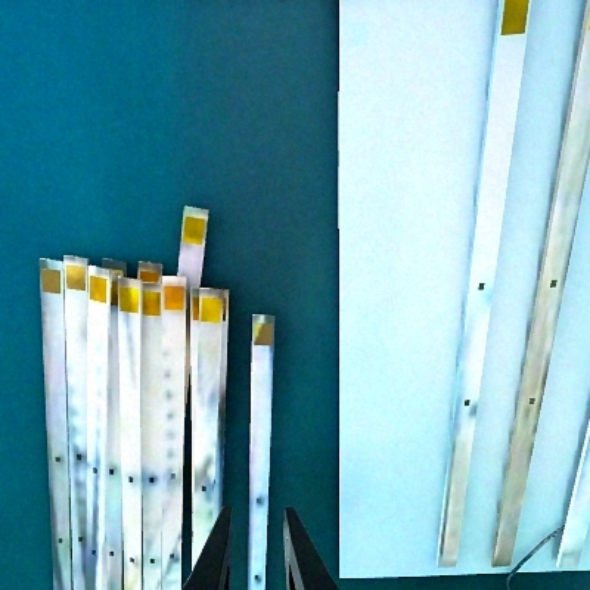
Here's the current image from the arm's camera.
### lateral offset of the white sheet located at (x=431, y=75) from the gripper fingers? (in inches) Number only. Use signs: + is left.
-2.2

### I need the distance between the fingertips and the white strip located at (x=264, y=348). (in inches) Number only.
2.4

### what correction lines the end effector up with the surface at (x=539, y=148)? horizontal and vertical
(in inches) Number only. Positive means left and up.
(-3.8, 4.9)

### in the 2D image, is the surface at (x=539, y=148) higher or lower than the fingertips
higher

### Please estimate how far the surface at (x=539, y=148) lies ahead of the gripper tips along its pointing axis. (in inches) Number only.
1.2

